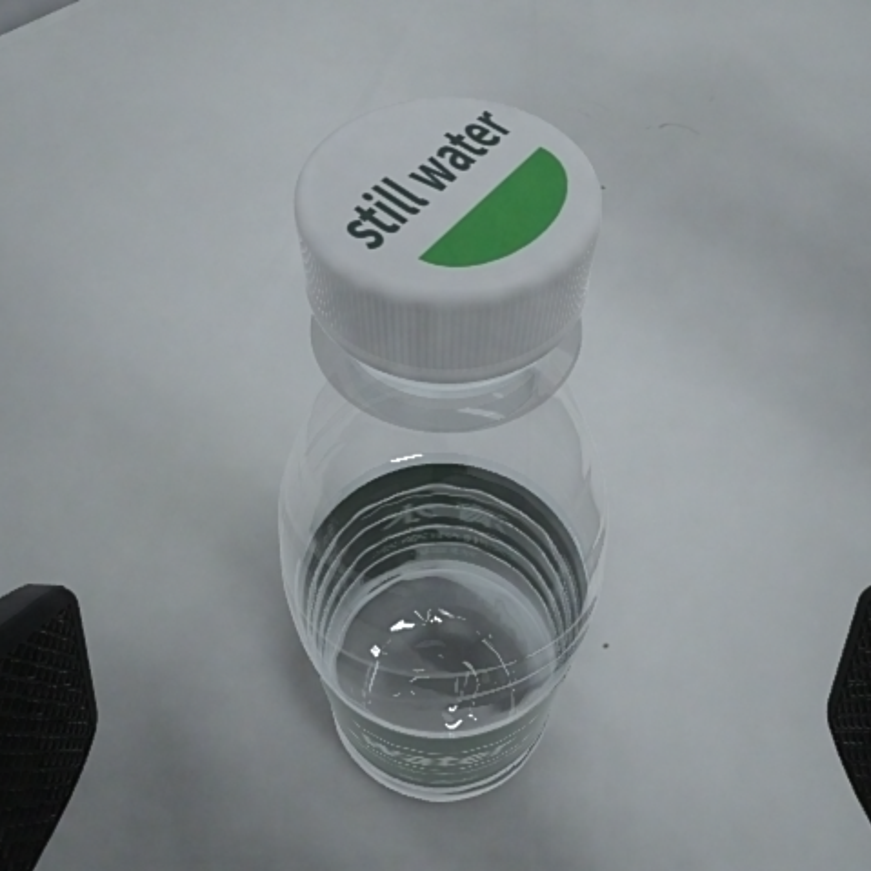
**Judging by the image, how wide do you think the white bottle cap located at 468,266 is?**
2.8 cm

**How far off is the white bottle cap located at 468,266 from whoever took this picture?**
7.0 cm

